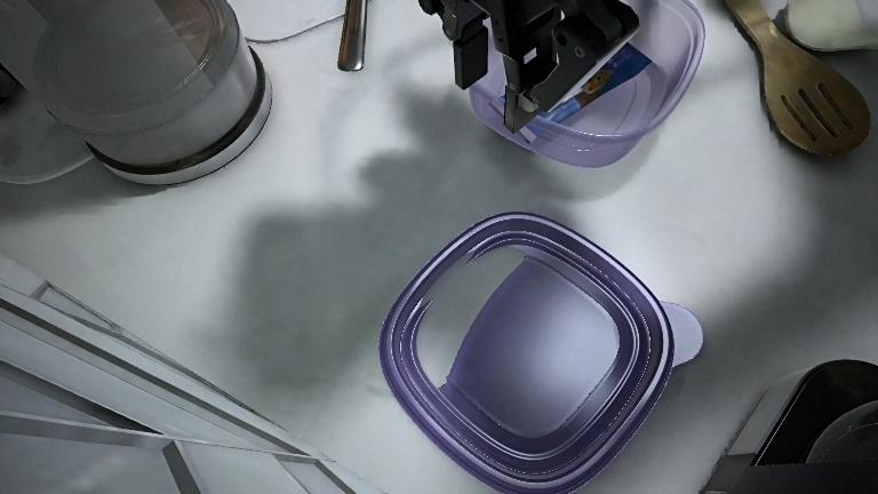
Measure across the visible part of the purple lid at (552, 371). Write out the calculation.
True size ~ 16.9 cm
Edge pixels: (420, 269), (634, 435)
Apparent size = sqrt((634 - 420)**2 + (435 - 269)**2) = 271 px
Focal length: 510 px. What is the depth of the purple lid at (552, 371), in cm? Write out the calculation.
Distance from the camera = focal length * true size / apparent size = 510 * 16.9 / 271 = 31.8 cm
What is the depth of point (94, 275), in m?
0.380
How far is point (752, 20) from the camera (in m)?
0.432
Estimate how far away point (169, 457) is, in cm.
13.3
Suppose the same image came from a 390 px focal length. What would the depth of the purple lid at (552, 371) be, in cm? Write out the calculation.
Distance from the camera = focal length * true size / apparent size = 390 * 16.9 / 271 = 24.3 cm
